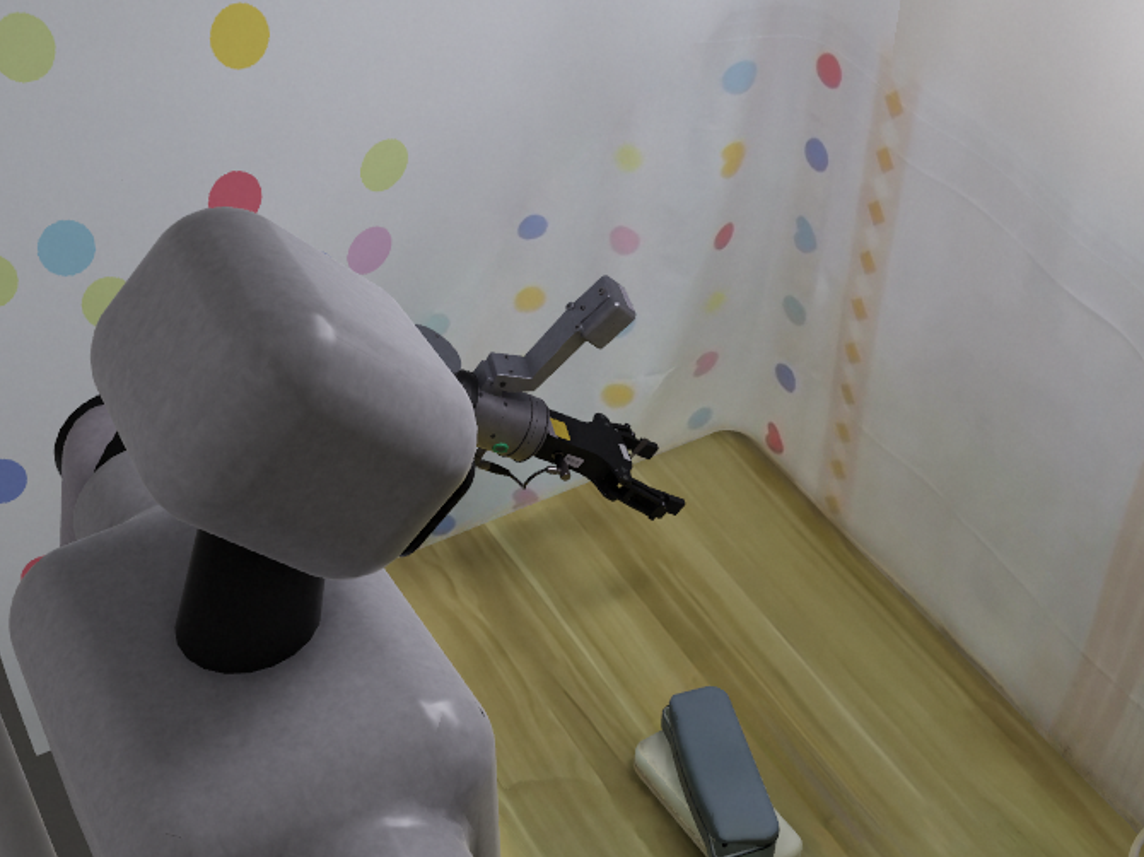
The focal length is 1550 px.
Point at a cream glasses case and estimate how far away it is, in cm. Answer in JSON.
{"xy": [666, 784], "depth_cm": 131.9}
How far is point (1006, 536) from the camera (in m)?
1.331
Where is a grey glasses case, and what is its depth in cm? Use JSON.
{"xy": [712, 722], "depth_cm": 130.6}
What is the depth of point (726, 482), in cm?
163.3
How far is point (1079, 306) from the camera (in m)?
1.120
